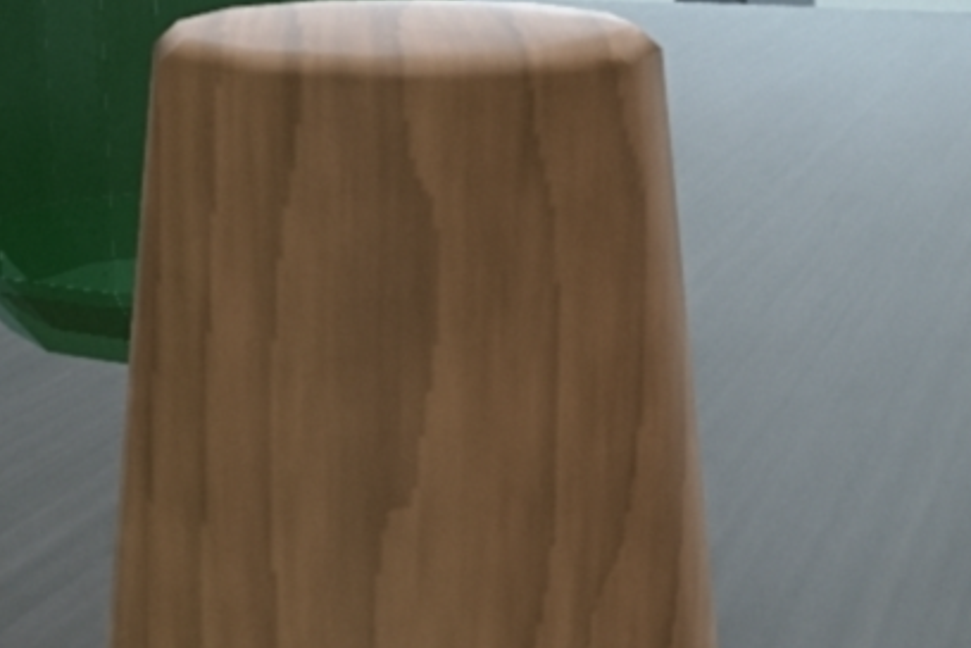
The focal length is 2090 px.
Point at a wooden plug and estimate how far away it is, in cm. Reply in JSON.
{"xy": [360, 241], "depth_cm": 8.3}
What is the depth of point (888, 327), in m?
0.231
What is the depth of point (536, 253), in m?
0.084
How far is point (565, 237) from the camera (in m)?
0.085
